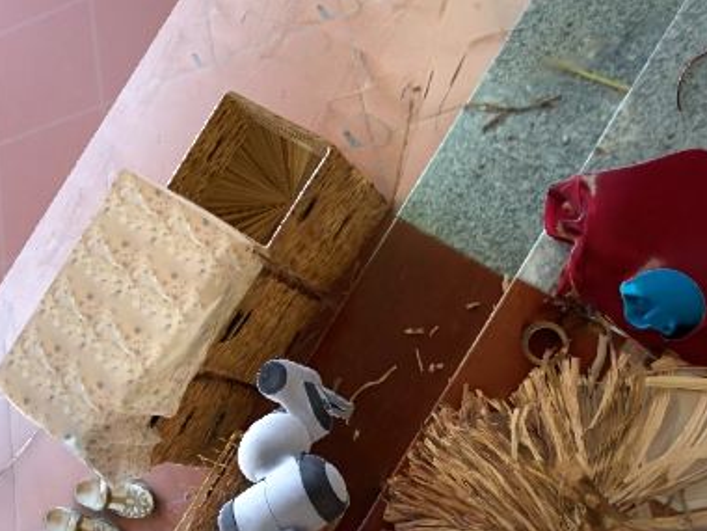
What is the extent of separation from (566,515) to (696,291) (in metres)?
0.470

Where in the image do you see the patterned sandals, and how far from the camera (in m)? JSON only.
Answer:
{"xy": [140, 502], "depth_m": 2.372}

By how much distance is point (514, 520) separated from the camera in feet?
5.714

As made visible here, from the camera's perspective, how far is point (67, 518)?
2.440 metres

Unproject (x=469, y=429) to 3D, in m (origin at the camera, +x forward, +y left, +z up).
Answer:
(1.849, -0.225, -0.320)

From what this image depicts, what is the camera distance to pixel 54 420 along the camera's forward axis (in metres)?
1.891

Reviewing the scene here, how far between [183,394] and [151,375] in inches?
5.06

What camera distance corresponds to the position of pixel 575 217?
76.16 inches

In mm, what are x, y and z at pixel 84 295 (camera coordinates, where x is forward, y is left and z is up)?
(1946, 580, -65)

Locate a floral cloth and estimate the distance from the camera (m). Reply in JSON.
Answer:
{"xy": [125, 265], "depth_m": 1.932}

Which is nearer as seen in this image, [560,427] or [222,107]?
[560,427]

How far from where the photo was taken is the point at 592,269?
1849 millimetres

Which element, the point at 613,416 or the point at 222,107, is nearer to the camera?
the point at 613,416

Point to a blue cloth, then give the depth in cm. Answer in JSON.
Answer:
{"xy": [663, 289], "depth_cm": 177.3}

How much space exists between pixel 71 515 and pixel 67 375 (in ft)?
2.301

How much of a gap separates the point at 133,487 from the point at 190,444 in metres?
0.314

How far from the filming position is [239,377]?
7.239 feet

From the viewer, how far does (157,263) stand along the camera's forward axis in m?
1.909

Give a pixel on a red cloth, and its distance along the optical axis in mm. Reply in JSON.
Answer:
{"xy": [672, 198], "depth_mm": 1823}

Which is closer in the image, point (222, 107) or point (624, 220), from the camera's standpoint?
point (624, 220)

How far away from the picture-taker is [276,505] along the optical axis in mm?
1454
